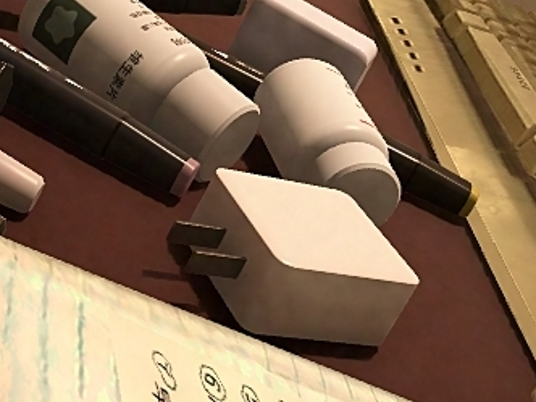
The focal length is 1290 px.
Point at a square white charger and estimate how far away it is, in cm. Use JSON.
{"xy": [322, 246], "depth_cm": 33.6}
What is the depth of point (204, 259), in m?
0.322
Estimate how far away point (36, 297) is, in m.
0.259
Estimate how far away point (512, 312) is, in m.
0.410
